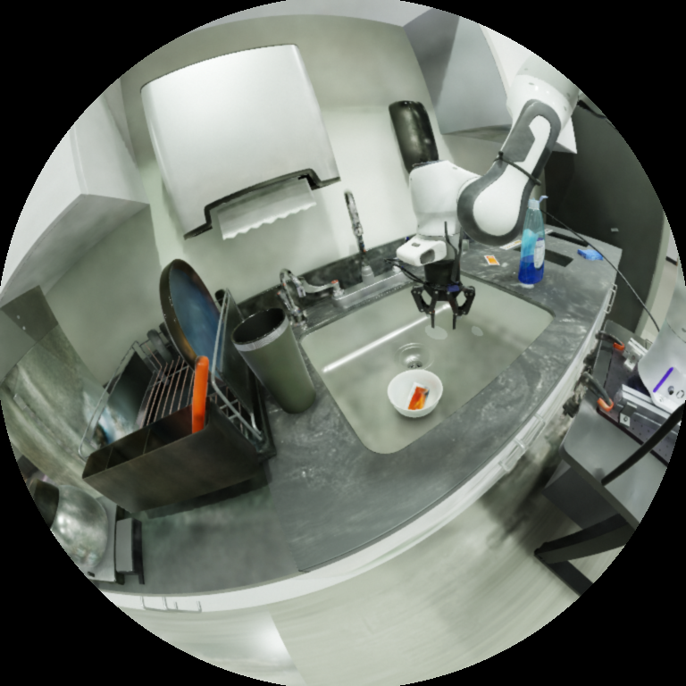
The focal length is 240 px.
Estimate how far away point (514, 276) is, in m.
0.562
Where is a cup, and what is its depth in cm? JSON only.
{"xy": [267, 337], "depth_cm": 29.1}
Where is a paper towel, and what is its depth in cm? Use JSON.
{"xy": [238, 222], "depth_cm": 40.1}
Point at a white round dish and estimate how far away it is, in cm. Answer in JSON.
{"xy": [422, 377], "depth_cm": 52.7}
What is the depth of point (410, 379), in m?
0.538
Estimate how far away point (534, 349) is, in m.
0.346
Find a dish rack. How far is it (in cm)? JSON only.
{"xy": [122, 422], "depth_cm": 32.3}
